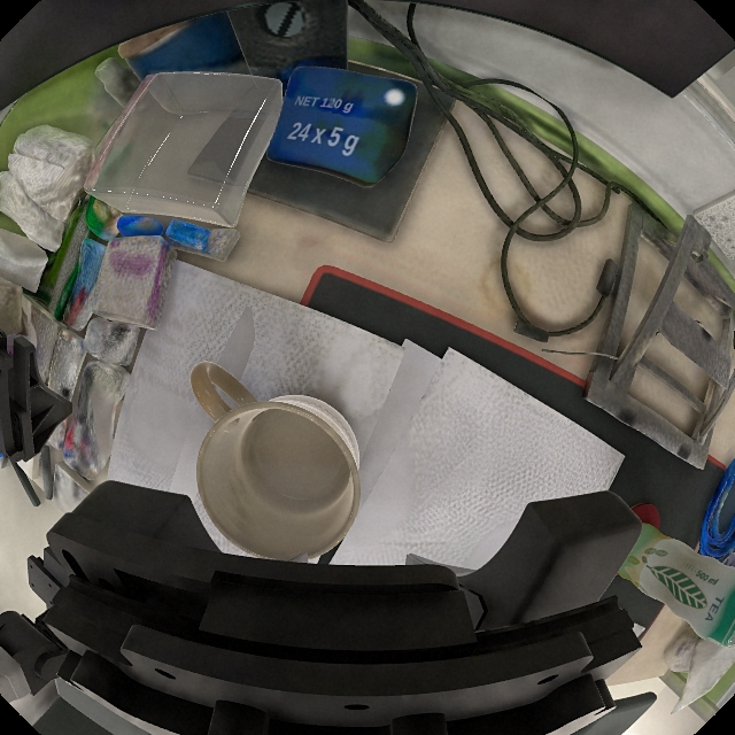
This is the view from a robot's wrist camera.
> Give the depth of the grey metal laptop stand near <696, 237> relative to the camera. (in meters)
It's about 0.186 meters away.
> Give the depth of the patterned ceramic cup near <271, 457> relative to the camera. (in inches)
About 9.5 inches.
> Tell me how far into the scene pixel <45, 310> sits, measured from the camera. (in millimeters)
243 millimeters.
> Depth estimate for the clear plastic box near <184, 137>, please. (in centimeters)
About 19.8 centimeters from the camera.
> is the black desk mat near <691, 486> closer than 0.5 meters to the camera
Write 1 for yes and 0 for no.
1
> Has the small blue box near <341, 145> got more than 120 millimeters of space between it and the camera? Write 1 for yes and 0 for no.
1
